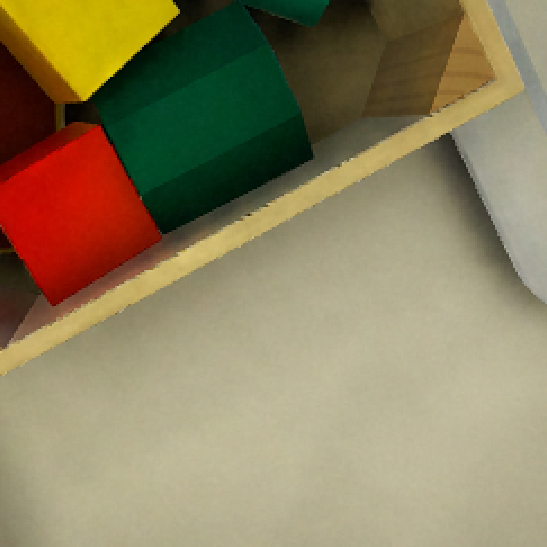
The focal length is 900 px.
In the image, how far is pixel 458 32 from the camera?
6.94 inches

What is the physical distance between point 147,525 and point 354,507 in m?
0.058

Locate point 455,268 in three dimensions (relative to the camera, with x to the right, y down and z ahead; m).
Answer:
(0.048, -0.001, 0.248)

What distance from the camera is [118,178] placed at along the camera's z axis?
0.629 feet

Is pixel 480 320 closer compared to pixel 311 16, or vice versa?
pixel 311 16

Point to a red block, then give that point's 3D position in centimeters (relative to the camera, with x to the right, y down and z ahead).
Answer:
(97, 228), at (-3.8, -1.0, 19.2)

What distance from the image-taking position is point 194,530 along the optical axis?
251mm

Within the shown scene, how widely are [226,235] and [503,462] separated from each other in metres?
0.126

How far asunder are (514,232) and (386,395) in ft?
0.179

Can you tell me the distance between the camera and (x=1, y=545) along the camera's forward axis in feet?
0.803

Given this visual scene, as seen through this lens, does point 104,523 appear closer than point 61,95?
No

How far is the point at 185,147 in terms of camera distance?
0.191 m

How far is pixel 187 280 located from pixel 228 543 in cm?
7.6

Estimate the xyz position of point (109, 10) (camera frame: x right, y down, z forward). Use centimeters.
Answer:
(-3.4, -5.5, 18.5)

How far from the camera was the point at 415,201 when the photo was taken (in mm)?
244

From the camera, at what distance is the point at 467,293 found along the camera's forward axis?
250 mm

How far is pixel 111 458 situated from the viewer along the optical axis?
0.803 ft

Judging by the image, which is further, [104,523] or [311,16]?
[104,523]
